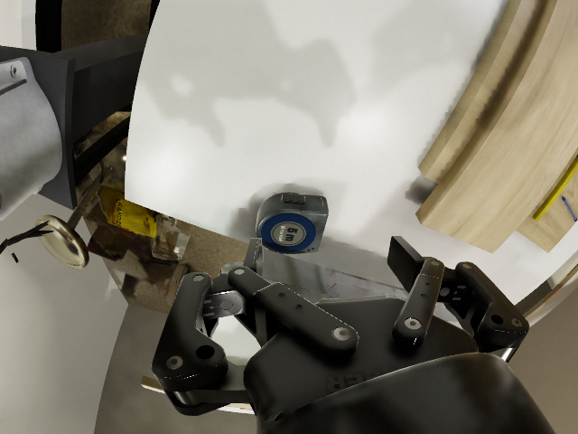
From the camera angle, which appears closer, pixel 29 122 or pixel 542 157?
pixel 29 122

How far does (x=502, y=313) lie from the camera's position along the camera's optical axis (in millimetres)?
70

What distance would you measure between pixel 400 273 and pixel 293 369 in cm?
10.3

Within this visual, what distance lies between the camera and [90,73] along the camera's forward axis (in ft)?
0.758

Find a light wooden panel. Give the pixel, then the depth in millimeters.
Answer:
[499, 55], 127 millimeters

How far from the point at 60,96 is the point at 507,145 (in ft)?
1.424

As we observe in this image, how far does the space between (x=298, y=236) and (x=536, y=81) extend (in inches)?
11.28

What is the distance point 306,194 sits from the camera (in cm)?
24.7

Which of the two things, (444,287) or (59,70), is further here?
(59,70)

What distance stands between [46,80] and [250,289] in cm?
28.2

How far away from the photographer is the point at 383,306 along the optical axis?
89mm

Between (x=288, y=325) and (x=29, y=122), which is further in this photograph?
(x=29, y=122)

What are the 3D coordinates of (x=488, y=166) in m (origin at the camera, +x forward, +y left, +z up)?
(0.183, -0.192, 0.048)

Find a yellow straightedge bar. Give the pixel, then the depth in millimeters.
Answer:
(548, 203), 222 millimeters

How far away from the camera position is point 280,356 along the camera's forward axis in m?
0.068

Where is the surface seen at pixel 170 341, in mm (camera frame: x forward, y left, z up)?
(67, 38, -40)

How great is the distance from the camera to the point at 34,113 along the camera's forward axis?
0.449 feet

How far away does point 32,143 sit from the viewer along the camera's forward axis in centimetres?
14.2

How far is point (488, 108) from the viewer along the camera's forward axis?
0.531 feet
